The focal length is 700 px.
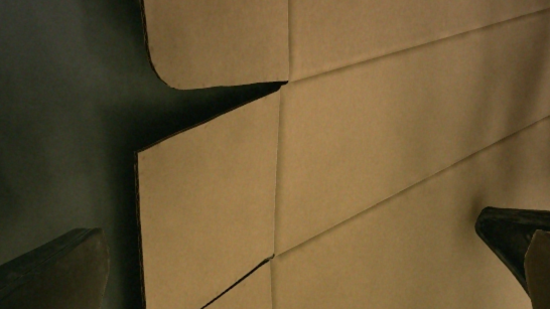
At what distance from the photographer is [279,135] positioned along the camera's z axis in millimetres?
212

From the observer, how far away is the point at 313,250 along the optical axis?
0.797 ft

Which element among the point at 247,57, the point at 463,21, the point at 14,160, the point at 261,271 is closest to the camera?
the point at 14,160

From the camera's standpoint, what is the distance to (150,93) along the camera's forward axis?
0.582 feet

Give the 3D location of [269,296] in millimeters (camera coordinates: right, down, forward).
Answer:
(-2, 47, 231)

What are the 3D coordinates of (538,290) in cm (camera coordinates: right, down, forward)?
(5.3, 2.8, 14.1)

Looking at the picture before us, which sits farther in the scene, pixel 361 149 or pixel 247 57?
pixel 361 149

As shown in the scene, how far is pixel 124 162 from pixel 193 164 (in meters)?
0.017

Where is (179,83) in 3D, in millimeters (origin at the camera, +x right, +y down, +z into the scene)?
(-22, -17, 163)

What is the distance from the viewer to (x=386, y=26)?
232mm

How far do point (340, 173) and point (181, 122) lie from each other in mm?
73

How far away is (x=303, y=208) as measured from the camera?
231 millimetres

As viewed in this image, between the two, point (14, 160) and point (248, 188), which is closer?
point (14, 160)

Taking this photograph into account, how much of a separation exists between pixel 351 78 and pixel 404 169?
0.194ft

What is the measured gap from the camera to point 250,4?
182 millimetres

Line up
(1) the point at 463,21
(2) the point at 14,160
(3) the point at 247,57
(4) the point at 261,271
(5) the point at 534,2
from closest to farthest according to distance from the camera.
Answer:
(2) the point at 14,160 < (3) the point at 247,57 < (4) the point at 261,271 < (1) the point at 463,21 < (5) the point at 534,2

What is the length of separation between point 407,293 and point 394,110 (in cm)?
9.0

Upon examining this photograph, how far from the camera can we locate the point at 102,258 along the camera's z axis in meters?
0.148

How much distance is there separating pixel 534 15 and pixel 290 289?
0.545ft

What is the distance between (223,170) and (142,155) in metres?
0.033

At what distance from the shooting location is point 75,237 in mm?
140

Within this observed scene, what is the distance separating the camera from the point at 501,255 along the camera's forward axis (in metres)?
0.311

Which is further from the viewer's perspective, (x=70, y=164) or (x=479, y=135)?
(x=479, y=135)
